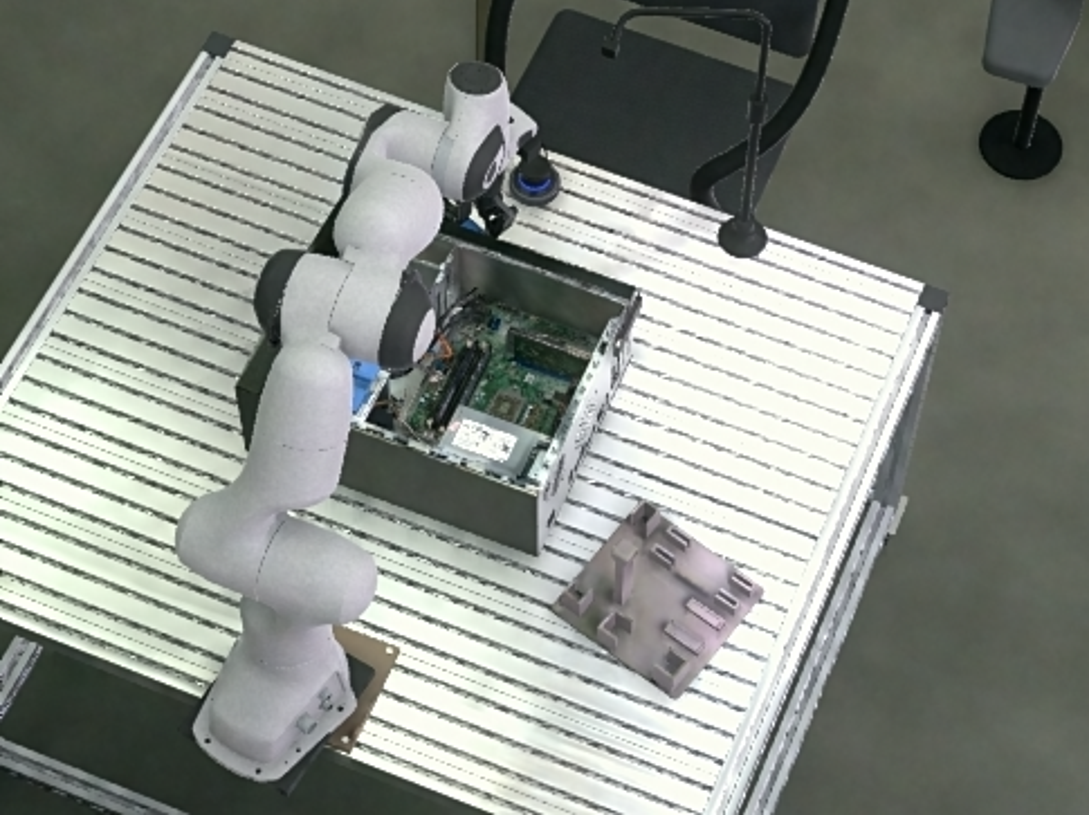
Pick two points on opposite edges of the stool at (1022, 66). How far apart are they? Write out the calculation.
True span ≈ 13.3 cm
Endpoints: (981, 60), (1057, 71)
Span in the image = sqrt((1057 - 981)^2 + (71 - 60)^2) = 77 px
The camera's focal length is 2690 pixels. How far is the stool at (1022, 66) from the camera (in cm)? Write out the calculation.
Depth = focal length * true span / span in the image = 2690 * 13.3 / 77 = 464.6 cm
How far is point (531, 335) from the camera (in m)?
3.796
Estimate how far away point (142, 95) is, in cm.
502.5
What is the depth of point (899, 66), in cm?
516.8
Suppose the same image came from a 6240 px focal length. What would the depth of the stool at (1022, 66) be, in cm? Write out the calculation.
Depth = focal length * true span / span in the image = 6240 * 13.3 / 77 = 1077.8 cm
